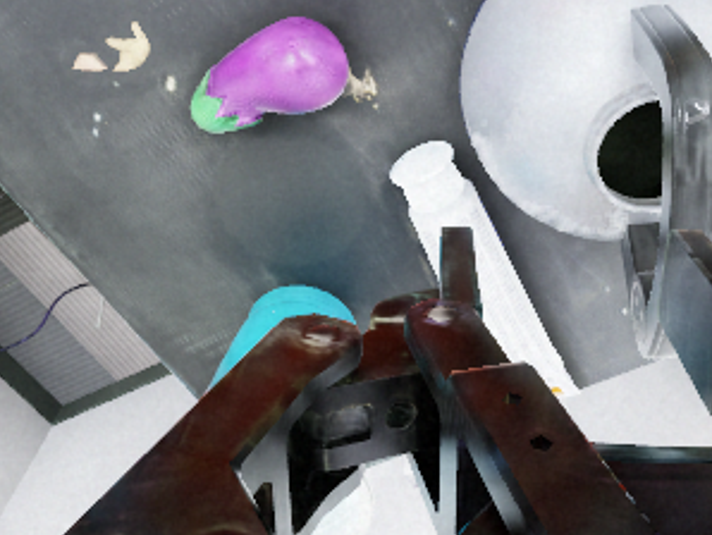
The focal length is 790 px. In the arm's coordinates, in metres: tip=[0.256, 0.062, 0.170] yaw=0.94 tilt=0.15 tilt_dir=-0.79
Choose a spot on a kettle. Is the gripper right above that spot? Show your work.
Kettle: at (612, 108)
Spot straight below the gripper: (513, 45)
Gap right in the image ≈ 0.033 m
Gap up in the image ≈ -0.012 m
Image right, in the arm's axes = (cos(yaw), sin(yaw)) = (cos(0.94), sin(0.94)) = (0.590, 0.808)
Image up, in the arm's axes = (-sin(yaw), cos(yaw)) = (-0.808, 0.590)
Move = gap right · image right + gap up · image up = 0.033 · (0.590, 0.808) + (-0.012) · (-0.808, 0.590) = (0.029, 0.020) m
Target = tip + move = (0.256, 0.062) + (0.029, 0.020) = (0.285, 0.082) m
Length of the move = √(0.029² + 0.020²) = 0.035 m
Lined up (within 0.02 m)? 0.035 ≥ 0.02, so no
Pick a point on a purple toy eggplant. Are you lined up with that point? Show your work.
Purple toy eggplant: at (228, 96)
Spot straight below the gripper: (513, 45)
Gap right in the image ≈ -0.119 m
Gap up in the image ≈ -0.035 m
Image right, in the arm's axes = (cos(yaw), sin(yaw)) = (cos(0.94), sin(0.94)) = (0.590, 0.808)
Image up, in the arm's axes = (-sin(yaw), cos(yaw)) = (-0.808, 0.590)
Move = gap right · image right + gap up · image up = -0.119 · (0.590, 0.808) + (-0.035) · (-0.808, 0.590) = (-0.042, -0.117) m
Target = tip + move = (0.256, 0.062) + (-0.042, -0.117) = (0.214, -0.055) m
Length of the move = √((-0.042)² + (-0.117)²) = 0.124 m
Lined up (within 0.02 m)? 0.124 ≥ 0.02, so no
